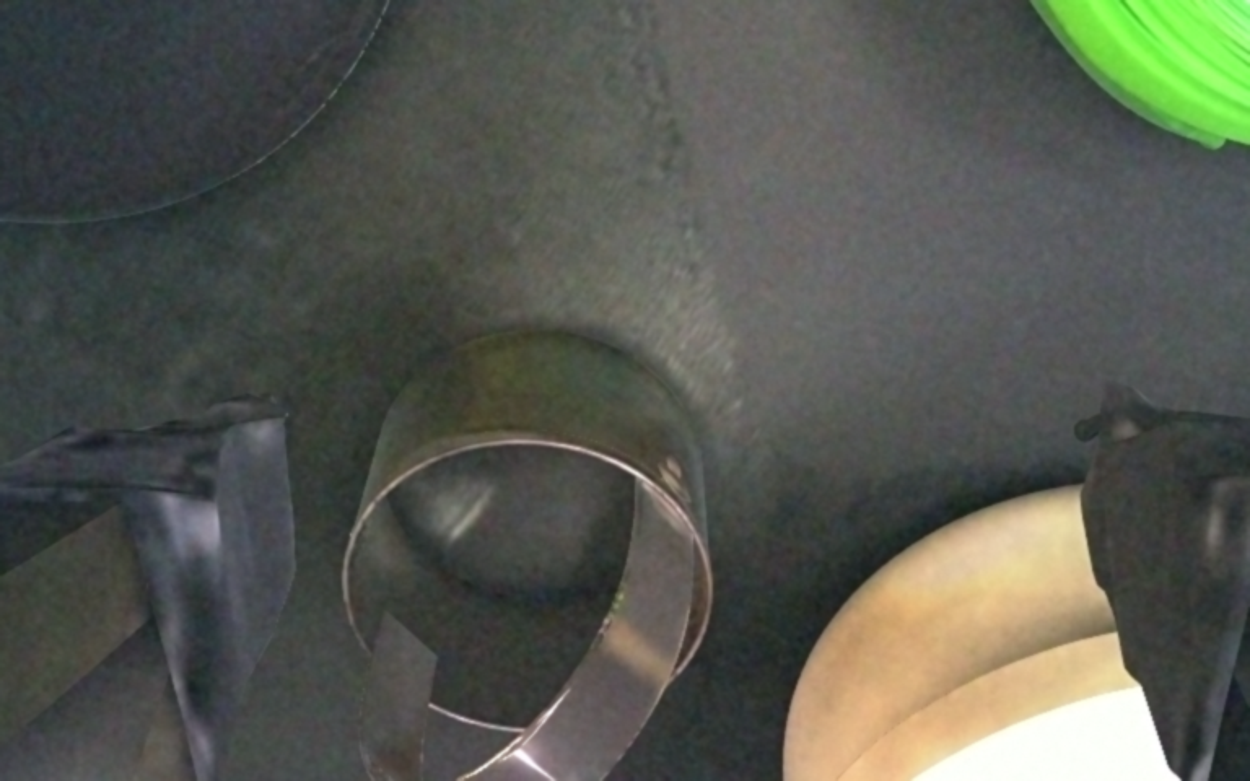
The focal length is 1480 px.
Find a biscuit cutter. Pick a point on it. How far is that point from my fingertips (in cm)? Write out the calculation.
Where the fingertips would meet: pixel (682, 443), depth ≈ 12.1 cm
Biscuit cutter: pixel (614, 637), depth ≈ 18.0 cm
Forward = object depth − fingertip depth = 18.0 − 12.1 = 5.9 cm
Right of the fingertips ≈ -0.6 cm
Down from the fingertips ≈ 2.6 cm
Total distance = √(forward² + right² + down²) = √(5.9² + (-0.6)² + 2.6²) = 6.5 cm
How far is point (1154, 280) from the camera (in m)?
0.22
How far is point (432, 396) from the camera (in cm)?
21.8
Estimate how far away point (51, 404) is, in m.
0.23
